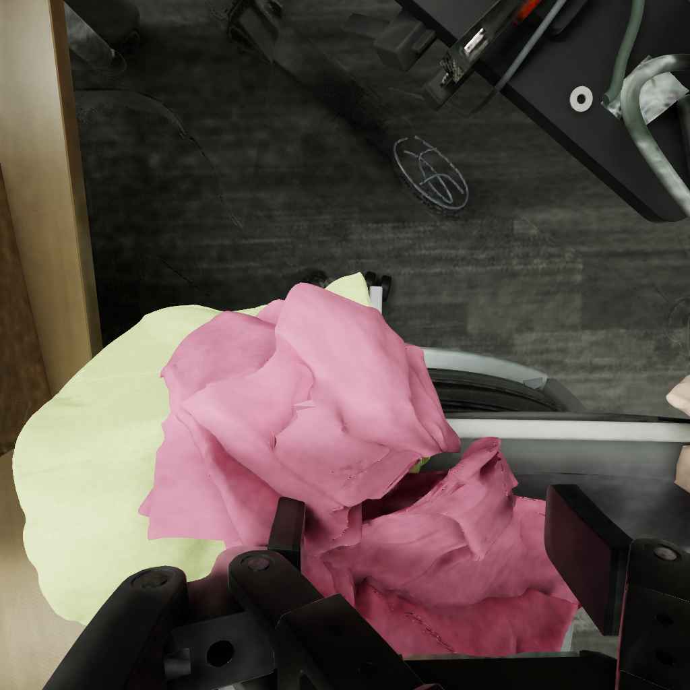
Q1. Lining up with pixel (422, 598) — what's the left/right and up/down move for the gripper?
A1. right by 4 mm and down by 40 mm

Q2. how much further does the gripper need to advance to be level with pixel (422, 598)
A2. 14 mm

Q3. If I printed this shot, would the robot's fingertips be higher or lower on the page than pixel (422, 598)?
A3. higher

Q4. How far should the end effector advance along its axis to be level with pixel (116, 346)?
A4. 116 mm

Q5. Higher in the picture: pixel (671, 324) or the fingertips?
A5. pixel (671, 324)

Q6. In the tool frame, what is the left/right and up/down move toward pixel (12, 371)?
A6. left by 301 mm and down by 30 mm

